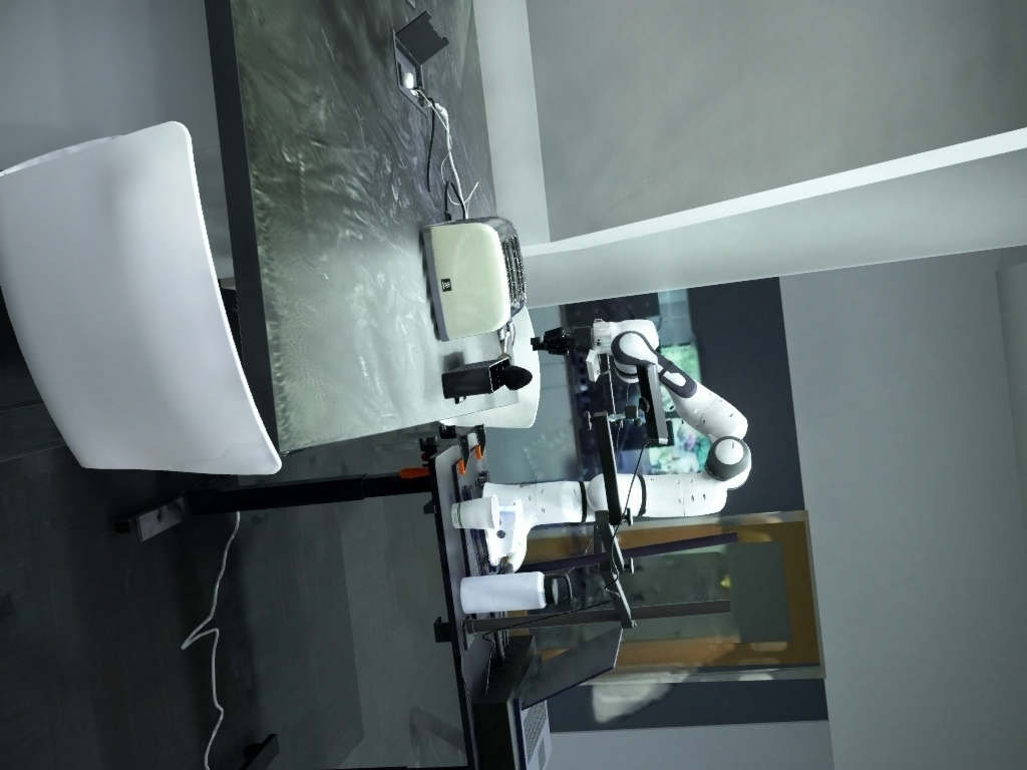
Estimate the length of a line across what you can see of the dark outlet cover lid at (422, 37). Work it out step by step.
Real size ≈ 9.1 cm
Edges: (402, 54), (434, 29)
Apparent size = √((434 - 402)² + (54 - 29)²) = 41 px
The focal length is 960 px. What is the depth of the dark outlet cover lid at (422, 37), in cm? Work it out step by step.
Distance from the camera = focal length · real size / apparent size = 960 · 9.1 / 41 = 213.1 cm
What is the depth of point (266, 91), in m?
1.359
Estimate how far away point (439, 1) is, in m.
2.559
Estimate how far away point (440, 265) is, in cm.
208.1
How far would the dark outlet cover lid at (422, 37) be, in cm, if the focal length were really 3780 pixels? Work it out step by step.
Distance from the camera = focal length · real size / apparent size = 3780 · 9.1 / 41 = 839.0 cm
